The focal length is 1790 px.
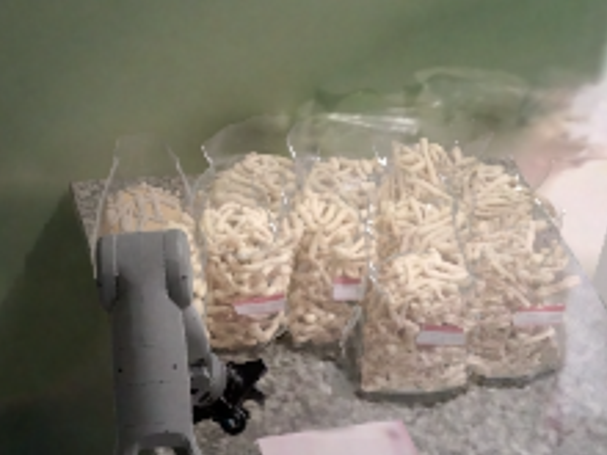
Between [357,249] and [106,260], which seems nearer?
[106,260]

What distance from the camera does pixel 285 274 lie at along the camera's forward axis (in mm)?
2934

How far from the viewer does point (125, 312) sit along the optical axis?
7.065 feet

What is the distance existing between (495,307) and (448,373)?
13.3 cm

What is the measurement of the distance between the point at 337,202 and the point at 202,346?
670mm

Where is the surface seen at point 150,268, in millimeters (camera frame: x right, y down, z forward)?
(-183, 50, 2161)

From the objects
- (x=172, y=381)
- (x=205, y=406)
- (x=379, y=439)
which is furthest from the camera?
(x=379, y=439)

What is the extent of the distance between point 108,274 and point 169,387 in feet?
0.507

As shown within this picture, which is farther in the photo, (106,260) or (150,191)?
(150,191)

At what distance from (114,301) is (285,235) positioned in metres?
0.795

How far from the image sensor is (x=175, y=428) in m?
2.137

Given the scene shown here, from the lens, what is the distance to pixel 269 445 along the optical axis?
2.824 m

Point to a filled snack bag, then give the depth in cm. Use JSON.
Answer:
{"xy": [315, 293], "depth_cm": 296.8}

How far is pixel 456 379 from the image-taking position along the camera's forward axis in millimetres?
2953

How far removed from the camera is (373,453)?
2.837 m

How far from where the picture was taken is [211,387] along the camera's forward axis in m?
2.517

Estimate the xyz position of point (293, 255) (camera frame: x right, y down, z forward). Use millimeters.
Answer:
(-16, 45, 2952)

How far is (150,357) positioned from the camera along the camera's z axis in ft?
7.016
